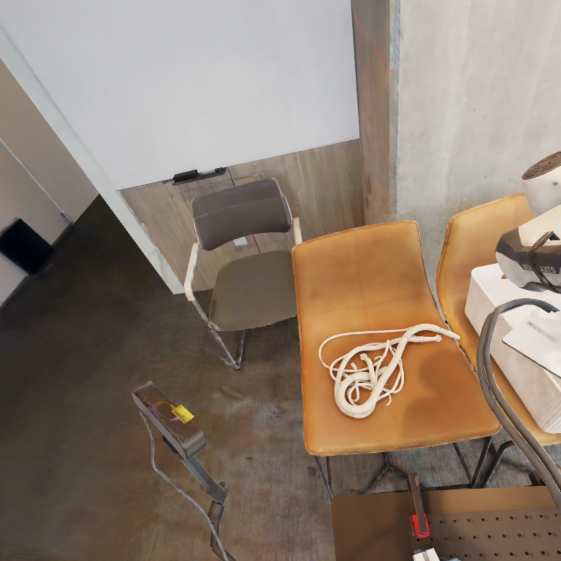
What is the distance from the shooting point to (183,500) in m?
1.438

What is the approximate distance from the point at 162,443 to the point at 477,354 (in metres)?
1.762

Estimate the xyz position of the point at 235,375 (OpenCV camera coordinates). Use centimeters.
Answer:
(-25.9, 54.4, 181.8)

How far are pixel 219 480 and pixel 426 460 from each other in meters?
0.919

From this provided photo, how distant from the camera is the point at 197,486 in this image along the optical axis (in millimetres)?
1463

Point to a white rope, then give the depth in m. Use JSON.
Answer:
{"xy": [367, 348], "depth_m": 0.925}

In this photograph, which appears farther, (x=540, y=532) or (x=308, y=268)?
(x=308, y=268)

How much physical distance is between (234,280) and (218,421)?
2.435 ft

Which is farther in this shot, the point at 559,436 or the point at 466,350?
the point at 466,350

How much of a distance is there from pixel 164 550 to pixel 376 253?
1487 mm

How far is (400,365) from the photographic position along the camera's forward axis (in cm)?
87.3

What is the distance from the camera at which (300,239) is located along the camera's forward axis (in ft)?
4.755

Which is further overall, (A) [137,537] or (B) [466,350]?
(A) [137,537]

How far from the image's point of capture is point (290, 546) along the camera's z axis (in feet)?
4.042

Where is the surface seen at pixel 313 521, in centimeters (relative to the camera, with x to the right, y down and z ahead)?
(13.1, 96.7, 126.9)

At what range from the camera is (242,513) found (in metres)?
1.347

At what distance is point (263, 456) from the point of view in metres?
1.483

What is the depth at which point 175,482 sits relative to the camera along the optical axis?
1.498 m

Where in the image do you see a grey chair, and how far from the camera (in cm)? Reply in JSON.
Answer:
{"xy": [266, 296], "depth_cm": 152.7}

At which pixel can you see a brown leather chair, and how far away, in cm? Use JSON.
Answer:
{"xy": [434, 405], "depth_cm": 78.7}
